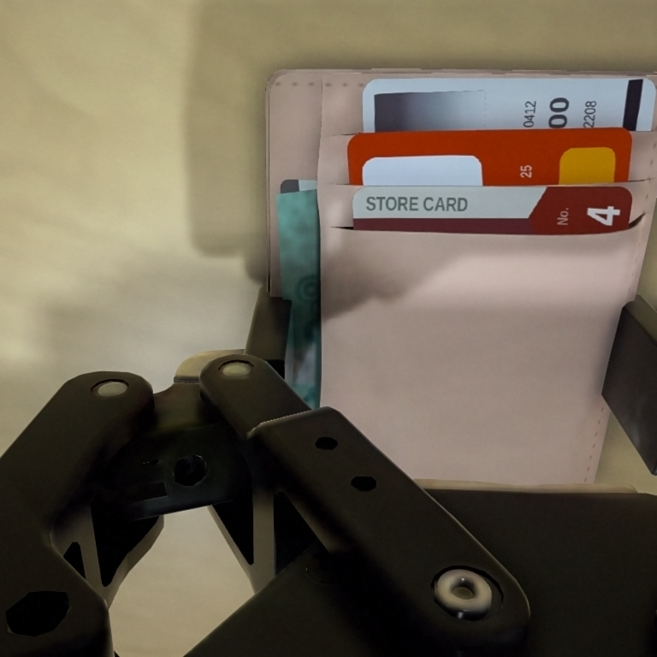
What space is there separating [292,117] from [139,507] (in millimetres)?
74

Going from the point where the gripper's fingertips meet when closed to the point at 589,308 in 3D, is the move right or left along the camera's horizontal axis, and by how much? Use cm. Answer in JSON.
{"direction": "right", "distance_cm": 2.7}

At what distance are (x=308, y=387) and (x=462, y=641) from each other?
9.7 centimetres

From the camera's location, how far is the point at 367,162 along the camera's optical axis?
13.6 cm

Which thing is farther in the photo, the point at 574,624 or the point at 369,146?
the point at 369,146

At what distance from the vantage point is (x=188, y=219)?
154 millimetres

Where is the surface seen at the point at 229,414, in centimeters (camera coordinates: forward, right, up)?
(10.4, -1.4, -1.2)

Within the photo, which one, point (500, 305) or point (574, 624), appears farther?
point (500, 305)

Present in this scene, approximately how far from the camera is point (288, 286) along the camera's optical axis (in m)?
0.15

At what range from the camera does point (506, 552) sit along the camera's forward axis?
0.08 metres

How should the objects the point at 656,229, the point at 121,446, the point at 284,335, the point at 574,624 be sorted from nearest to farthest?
the point at 574,624 < the point at 121,446 < the point at 284,335 < the point at 656,229

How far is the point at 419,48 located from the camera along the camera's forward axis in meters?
0.14

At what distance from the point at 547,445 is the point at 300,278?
67 millimetres

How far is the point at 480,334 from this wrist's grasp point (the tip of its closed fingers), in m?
0.02

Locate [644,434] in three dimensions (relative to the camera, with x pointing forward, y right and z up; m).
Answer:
(0.137, 0.059, -0.020)

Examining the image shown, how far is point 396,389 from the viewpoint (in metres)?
0.15

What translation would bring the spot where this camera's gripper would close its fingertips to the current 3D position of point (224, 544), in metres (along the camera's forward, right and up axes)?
(0.023, -0.053, -0.059)

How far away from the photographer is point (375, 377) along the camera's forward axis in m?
0.15

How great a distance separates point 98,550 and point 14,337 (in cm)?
7.3

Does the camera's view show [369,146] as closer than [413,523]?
No

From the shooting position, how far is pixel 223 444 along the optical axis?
4.47 inches

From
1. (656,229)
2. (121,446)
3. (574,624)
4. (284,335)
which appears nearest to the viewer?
(574,624)

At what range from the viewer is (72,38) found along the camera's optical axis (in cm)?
13.9

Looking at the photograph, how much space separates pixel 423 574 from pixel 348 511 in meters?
0.01

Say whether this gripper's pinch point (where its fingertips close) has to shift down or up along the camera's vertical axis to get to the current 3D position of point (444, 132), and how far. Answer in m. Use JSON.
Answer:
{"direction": "up", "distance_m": 0.034}

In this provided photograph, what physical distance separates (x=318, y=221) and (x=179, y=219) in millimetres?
31

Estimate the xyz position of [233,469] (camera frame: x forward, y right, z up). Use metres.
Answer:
(0.116, -0.015, -0.022)
